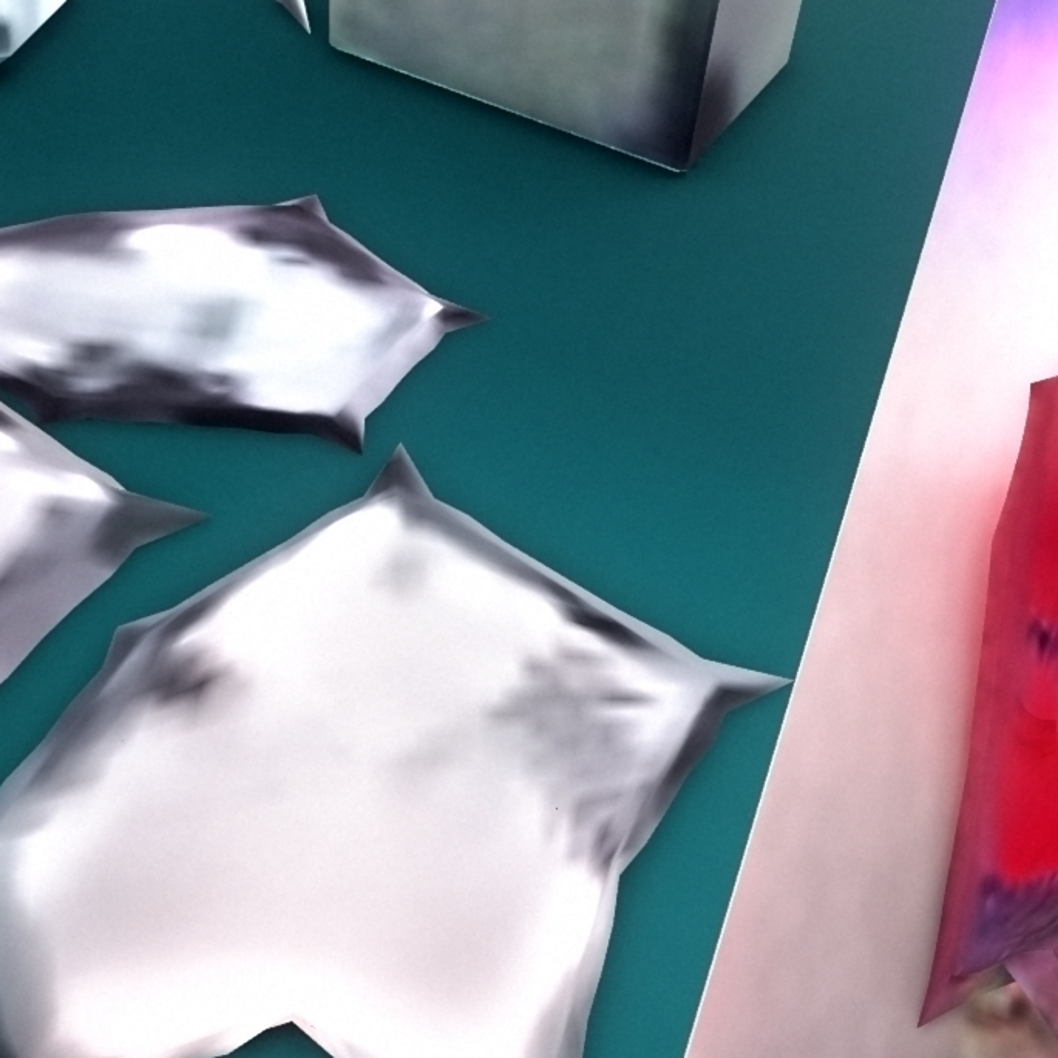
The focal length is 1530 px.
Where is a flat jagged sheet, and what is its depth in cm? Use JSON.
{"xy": [342, 765], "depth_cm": 36.5}
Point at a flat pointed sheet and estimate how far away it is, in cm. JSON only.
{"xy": [255, 309], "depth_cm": 48.7}
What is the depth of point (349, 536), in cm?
42.2
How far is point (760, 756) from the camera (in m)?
0.396
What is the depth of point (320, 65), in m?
0.618
